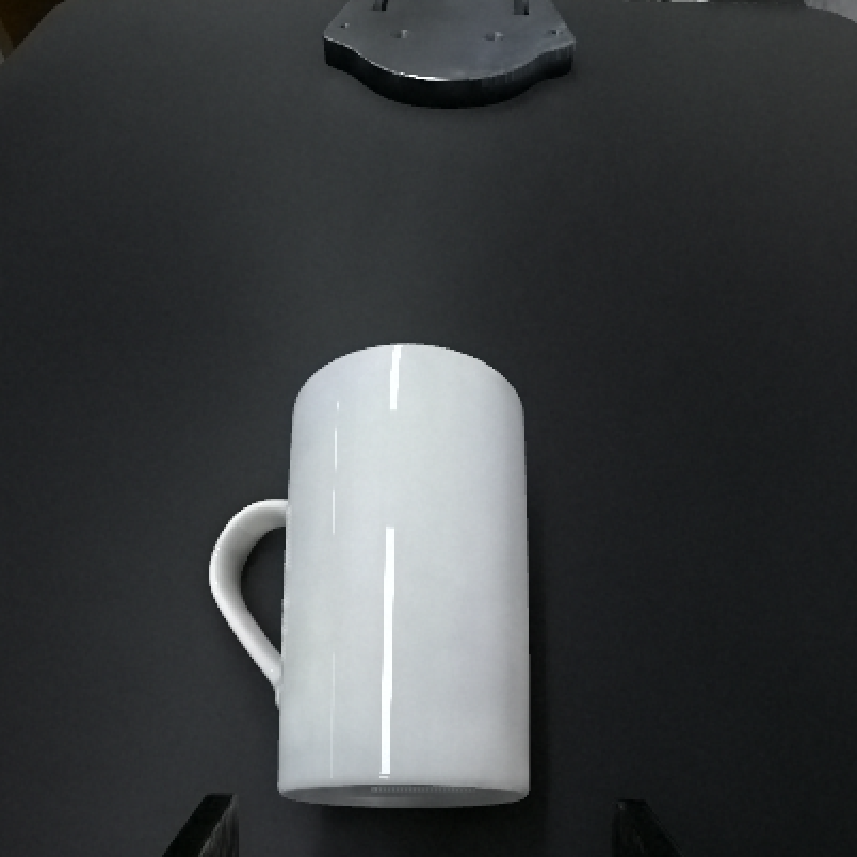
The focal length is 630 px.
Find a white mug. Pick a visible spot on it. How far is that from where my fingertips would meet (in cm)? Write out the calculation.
Where the fingertips would meet: pixel (421, 811), depth ≈ 15.6 cm
White mug: pixel (372, 440), depth ≈ 18.4 cm
Ahead = object depth − fingertip depth = 18.4 − 15.6 = 2.8 cm
Right of the fingertips ≈ -1.4 cm
Down from the fingertips ≈ -9.5 cm
Total distance = √(ahead² + right² + down²) = √(2.8² + (-1.4)² + (-9.5)²) = 10.0 cm
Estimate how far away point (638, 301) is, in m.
0.339
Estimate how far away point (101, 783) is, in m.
0.208
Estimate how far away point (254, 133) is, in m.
0.435
